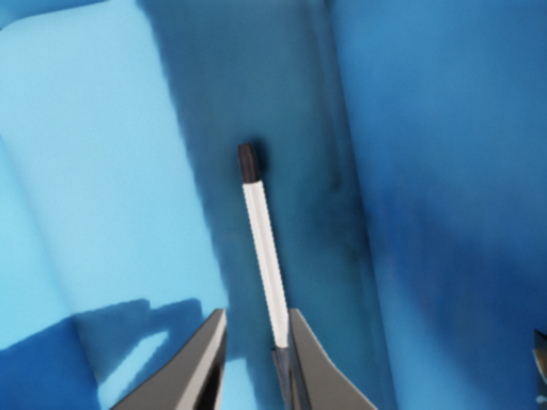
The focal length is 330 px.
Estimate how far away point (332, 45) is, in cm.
13.6
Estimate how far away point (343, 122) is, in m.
0.142
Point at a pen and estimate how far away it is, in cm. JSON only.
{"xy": [267, 243], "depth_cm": 14.1}
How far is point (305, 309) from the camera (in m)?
0.158
